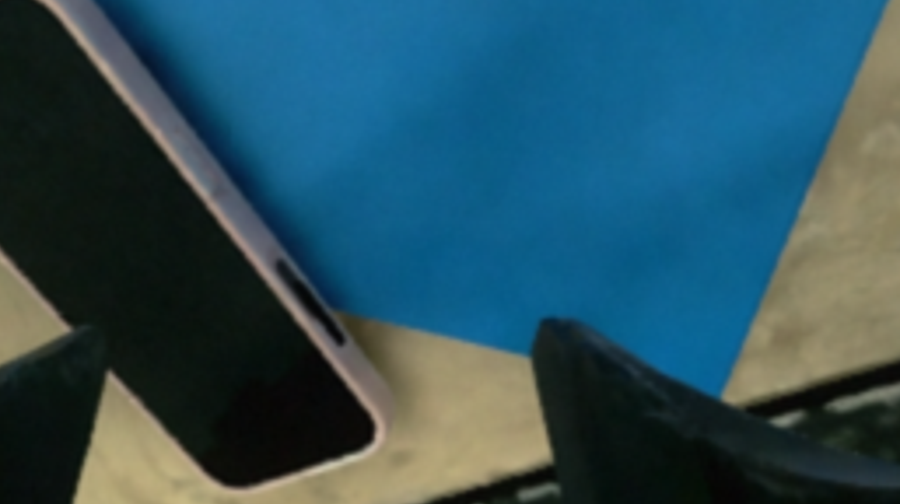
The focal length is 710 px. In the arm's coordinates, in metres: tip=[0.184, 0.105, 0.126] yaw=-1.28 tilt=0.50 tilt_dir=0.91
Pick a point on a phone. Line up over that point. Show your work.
Phone: pixel (64, 145)
Spot straight below the gripper: (395, 223)
Gap right in the image ≈ -0.081 m
Gap up in the image ≈ 0.017 m
Image right, in the arm's axes = (cos(yaw), sin(yaw)) = (cos(-1.28), sin(-1.28)) = (0.287, -0.958)
Image up, in the arm's axes = (-sin(yaw), cos(yaw)) = (0.958, 0.287)
Move = gap right × image right + gap up × image up = -0.081 × (0.287, -0.958) + 0.017 × (0.958, 0.287) = (-0.007, 0.082) m
Goal = tip + move = (0.184, 0.105) + (-0.007, 0.082) = (0.177, 0.187) m
Length of the move = √((-0.007)² + 0.082²) = 0.082 m
Already lined up (within 0.02 m)? 0.082 ≥ 0.02, so no
